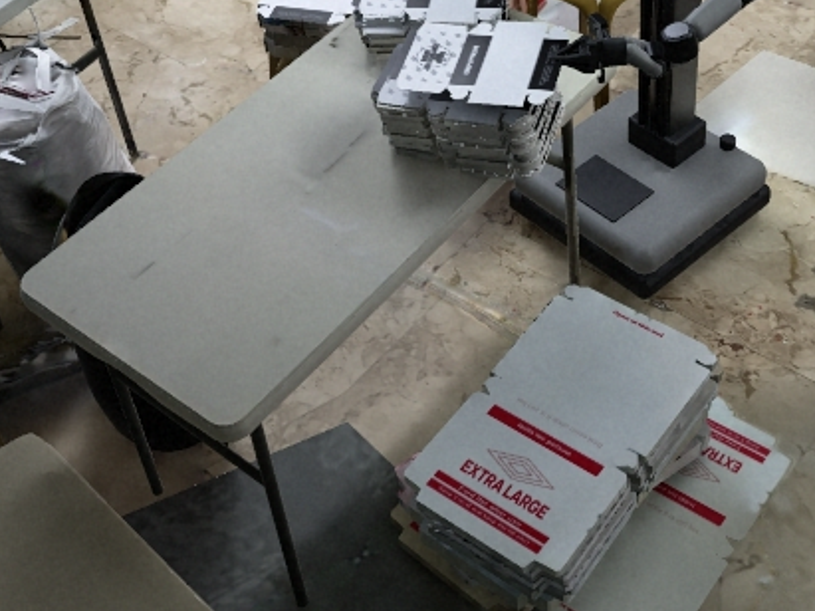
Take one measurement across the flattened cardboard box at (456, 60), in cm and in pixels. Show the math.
Real size ≈ 32.6 cm
Edge pixels: (396, 58), (560, 66)
Size in the image = √((560 − 396)² + (66 − 58)²) = 164 px
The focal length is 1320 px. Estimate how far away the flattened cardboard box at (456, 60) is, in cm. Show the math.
Depth = focal length × real size / size in the image = 1320 × 32.6 / 164 = 262.4 cm
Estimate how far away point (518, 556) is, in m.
2.45
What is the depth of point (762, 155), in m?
3.60
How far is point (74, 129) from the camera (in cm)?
315.1
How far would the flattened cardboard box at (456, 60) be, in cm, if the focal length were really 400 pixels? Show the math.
Depth = focal length × real size / size in the image = 400 × 32.6 / 164 = 79.5 cm
